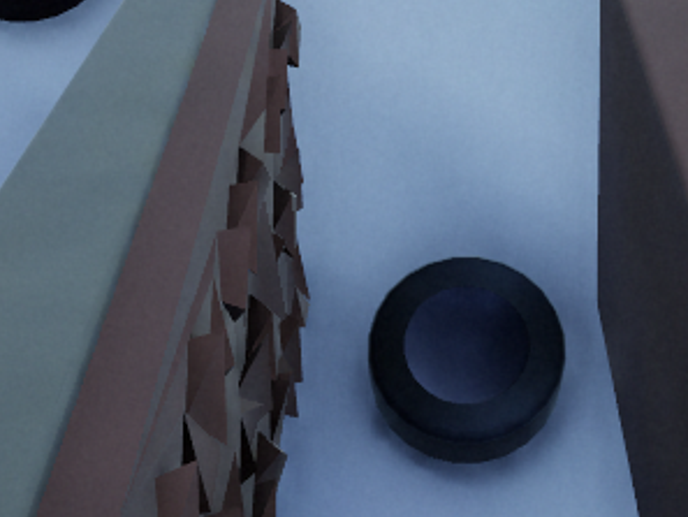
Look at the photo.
what is distance of the small black disc at (445, 344) to the camera Answer: Close to 10.5 centimetres.
what is distance of the point at (536, 133) to the camera Answer: Close to 11.4 centimetres.
what is distance of the point at (480, 161) to the camera Answer: Close to 11.4 centimetres.
what is distance of the point at (378, 26) to the camera Answer: Close to 11.8 centimetres.
